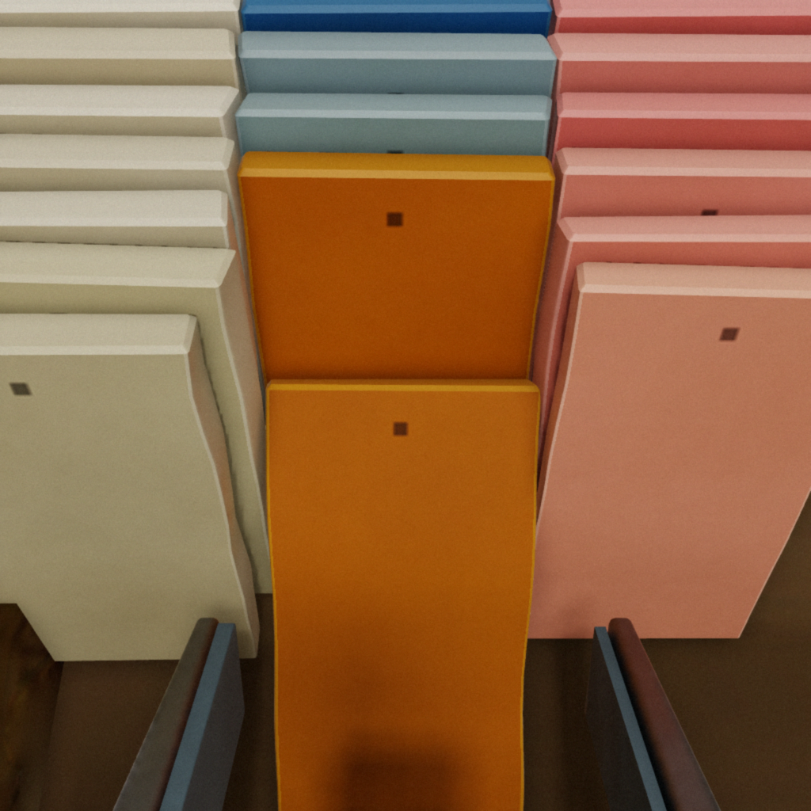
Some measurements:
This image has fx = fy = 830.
**Question:** What's the fingertip-to-target distance if the target is the pink wax slab @ (x=668, y=113)? (Unit: cm) Format: JSON
**Answer:** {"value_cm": 10.5}

**Question:** What's the fingertip-to-target distance if the target is the grey blue wax slab @ (x=267, y=118)? (Unit: cm) Format: JSON
**Answer:** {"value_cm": 9.9}

**Question:** What's the fingertip-to-target distance if the target is the orange wax slab @ (x=400, y=538)? (Unit: cm) Format: JSON
**Answer:** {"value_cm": 2.4}

**Question:** What's the fingertip-to-target distance if the target is the spot at (x=421, y=375)? (Unit: cm) Format: JSON
**Answer:** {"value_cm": 5.4}

**Question:** What's the fingertip-to-target distance if the target is the spot at (x=580, y=73)? (Unit: cm) Format: JSON
**Answer:** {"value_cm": 10.7}

**Question:** What's the fingertip-to-target distance if the target is the spot at (x=301, y=13)? (Unit: cm) Format: JSON
**Answer:** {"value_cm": 11.5}

